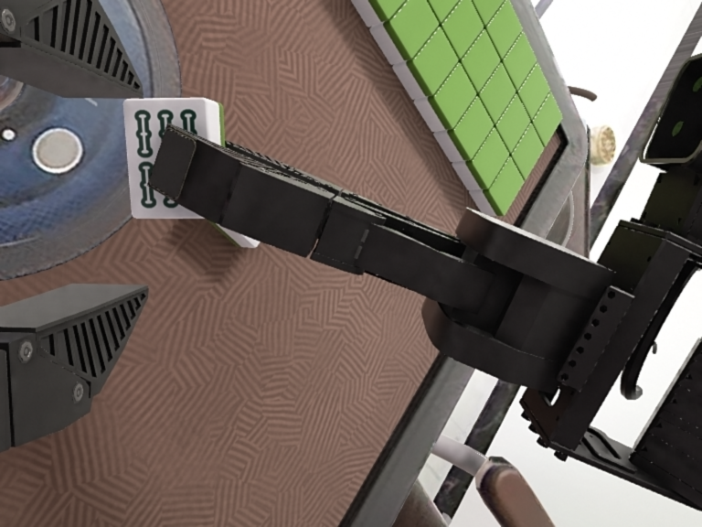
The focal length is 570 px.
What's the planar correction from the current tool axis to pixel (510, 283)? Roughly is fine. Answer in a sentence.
Aligning the claw with pixel (510, 283) in the end effector's frame takes 6 inches to the right and 1 inch down.
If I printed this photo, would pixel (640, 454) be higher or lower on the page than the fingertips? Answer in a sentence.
Pixel (640, 454) is lower in the photo.
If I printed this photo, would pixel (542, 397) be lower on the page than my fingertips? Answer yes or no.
Yes.
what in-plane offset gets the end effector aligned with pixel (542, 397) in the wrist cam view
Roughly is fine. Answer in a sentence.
To center pixel (542, 397) on the tool axis, the gripper moves 7 inches to the right and 3 inches down.
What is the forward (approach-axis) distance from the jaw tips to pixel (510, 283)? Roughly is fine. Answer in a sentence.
The axial distance from the jaws to pixel (510, 283) is 1 inch.
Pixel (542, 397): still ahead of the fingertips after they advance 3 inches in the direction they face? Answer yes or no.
No
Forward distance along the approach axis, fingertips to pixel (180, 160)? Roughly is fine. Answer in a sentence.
The gripper's remaining advance to be level with pixel (180, 160) is 1 inch.
